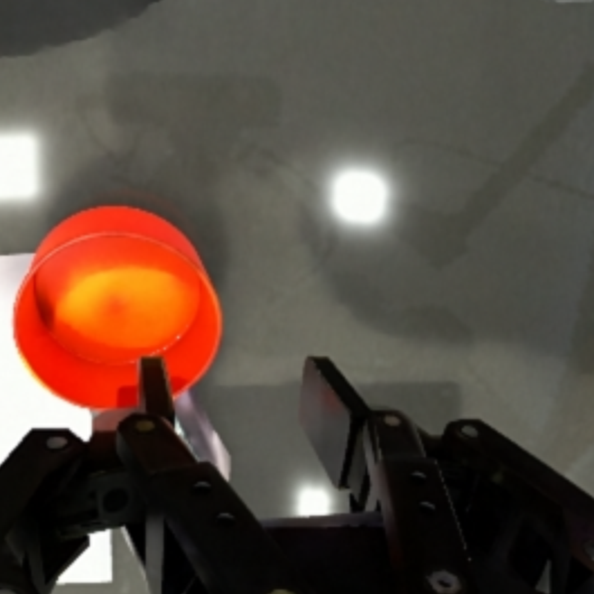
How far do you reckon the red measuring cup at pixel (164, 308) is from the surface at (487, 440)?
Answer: About 14.4 cm apart.
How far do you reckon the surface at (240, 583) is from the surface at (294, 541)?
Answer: About 2.2 cm apart.
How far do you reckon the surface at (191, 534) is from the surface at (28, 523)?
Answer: About 3.0 cm apart.
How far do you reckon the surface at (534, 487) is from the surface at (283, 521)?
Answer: About 5.5 cm apart.
